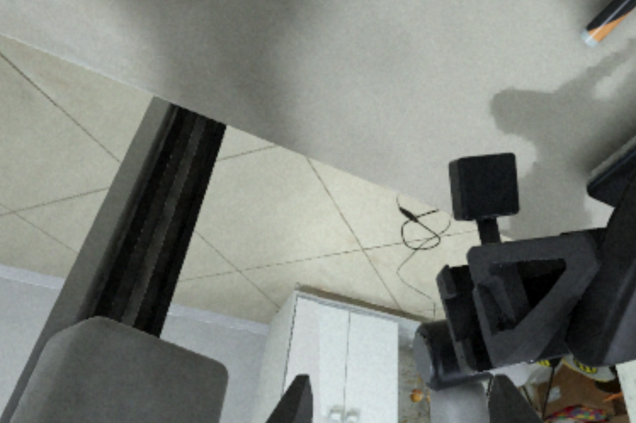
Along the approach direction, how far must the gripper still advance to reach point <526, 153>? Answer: 0.30 m.
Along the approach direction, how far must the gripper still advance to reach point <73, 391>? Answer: 0.15 m.
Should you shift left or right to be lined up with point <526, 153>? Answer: Right.
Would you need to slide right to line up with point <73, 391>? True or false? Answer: False.
